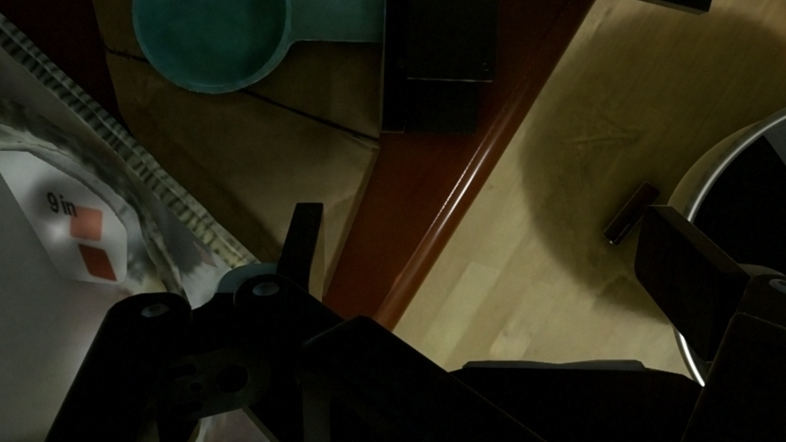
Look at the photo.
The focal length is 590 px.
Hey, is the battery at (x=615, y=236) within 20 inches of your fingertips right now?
yes
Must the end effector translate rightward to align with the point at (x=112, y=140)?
no
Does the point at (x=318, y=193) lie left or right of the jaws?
left
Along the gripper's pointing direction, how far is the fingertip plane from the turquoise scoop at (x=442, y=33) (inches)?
3.3
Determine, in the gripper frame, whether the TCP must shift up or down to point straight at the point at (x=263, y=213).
down
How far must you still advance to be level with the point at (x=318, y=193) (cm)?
11.3
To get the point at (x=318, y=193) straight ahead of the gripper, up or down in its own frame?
down
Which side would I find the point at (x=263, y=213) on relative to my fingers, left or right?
left
